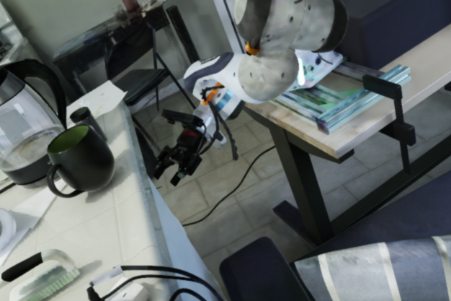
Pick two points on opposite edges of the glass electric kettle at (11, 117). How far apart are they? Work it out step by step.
Physical span ≈ 24.3 cm
Edges: (11, 62), (11, 179)
Span in pixels = 179 - 62 = 117 px
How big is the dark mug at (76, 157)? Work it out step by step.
Physical span ≈ 12.8 cm
Edges: (68, 128), (86, 191)
Span in pixels = √((86 - 68)² + (191 - 128)²) = 66 px
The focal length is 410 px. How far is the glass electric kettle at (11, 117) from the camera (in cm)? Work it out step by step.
Distance = focal length · physical span / span in pixels = 410 · 24.3 / 117 = 85.2 cm
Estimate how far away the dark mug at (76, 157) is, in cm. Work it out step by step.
Distance = focal length · physical span / span in pixels = 410 · 12.8 / 66 = 79.5 cm
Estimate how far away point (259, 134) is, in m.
2.49
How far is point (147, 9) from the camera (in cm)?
265.4
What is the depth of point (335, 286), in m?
0.58
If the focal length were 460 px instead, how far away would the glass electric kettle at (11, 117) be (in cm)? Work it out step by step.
Distance = focal length · physical span / span in pixels = 460 · 24.3 / 117 = 95.5 cm
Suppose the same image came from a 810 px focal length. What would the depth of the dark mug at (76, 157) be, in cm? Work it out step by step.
Distance = focal length · physical span / span in pixels = 810 · 12.8 / 66 = 157.1 cm
